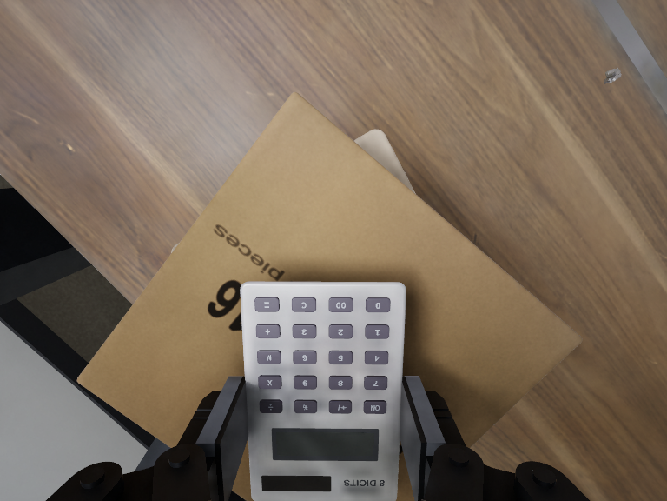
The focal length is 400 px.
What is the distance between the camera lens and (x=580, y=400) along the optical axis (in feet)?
1.288

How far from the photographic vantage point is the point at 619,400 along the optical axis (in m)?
0.393

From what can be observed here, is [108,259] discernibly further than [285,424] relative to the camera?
Yes

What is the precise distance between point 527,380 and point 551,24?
29.4cm

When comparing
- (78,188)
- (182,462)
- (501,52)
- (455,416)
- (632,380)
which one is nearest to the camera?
(182,462)

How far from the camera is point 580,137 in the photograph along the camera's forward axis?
0.336m

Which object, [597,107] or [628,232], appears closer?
[597,107]

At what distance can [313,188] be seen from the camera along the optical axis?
14.8 centimetres

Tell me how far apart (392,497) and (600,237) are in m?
0.319

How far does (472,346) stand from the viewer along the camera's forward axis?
16.2 centimetres

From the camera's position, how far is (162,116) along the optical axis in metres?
0.332

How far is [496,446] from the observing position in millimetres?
405

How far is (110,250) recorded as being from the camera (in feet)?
1.175

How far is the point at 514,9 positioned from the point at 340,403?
33.2 centimetres

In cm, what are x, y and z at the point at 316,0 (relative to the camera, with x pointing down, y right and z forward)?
(-19.7, -1.3, 31.2)

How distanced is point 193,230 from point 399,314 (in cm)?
8.4

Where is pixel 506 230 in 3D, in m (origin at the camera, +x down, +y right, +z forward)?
(-0.018, 0.155, 0.354)
